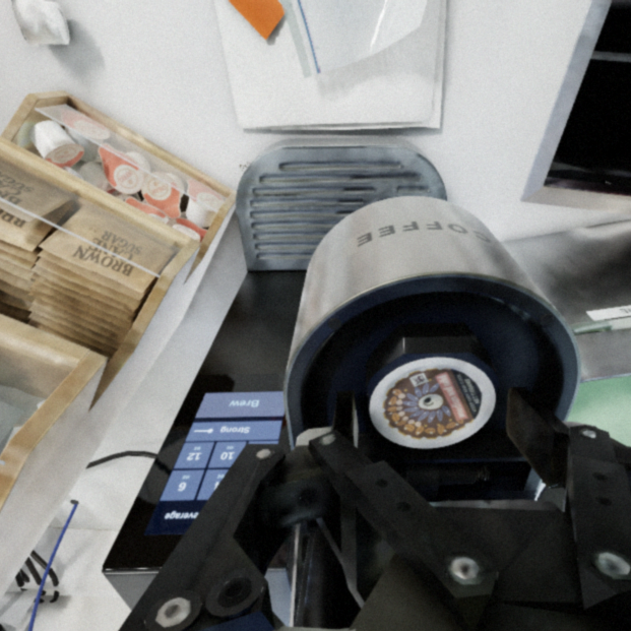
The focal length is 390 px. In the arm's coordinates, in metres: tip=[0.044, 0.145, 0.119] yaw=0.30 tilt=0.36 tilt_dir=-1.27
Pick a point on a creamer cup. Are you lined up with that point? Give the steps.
Creamer cup: at (47, 25)
Where the gripper would land: (415, 355)
Error right in the image ≈ -0.262 m
Error up in the image ≈ 0.151 m
Image right, in the arm's axes = (cos(yaw), sin(yaw)) = (cos(0.30), sin(0.30)) = (0.955, 0.296)
Image up, in the arm's axes = (-sin(yaw), cos(yaw)) = (-0.296, 0.955)
Move = error right × image right + error up × image up = -0.262 × (0.955, 0.296) + 0.151 × (-0.296, 0.955) = (-0.295, 0.067) m
Goal = tip + move = (0.044, 0.145) + (-0.295, 0.067) = (-0.251, 0.212) m
Length of the move = √((-0.295)² + 0.067²) = 0.303 m
Lined up (within 0.02 m)? 0.303 ≥ 0.02, so no
